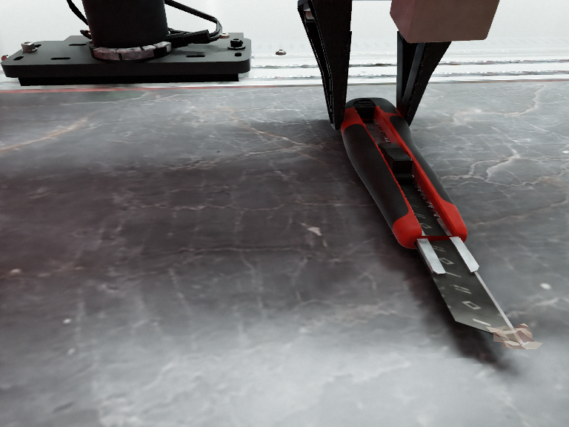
what depth is the surface at (6, 333) at
Answer: Approximately 14.8 centimeters
what depth is the surface at (473, 311) at
Answer: Approximately 14.2 centimeters
what depth is the surface at (61, 376) at
Answer: Approximately 13.4 centimeters
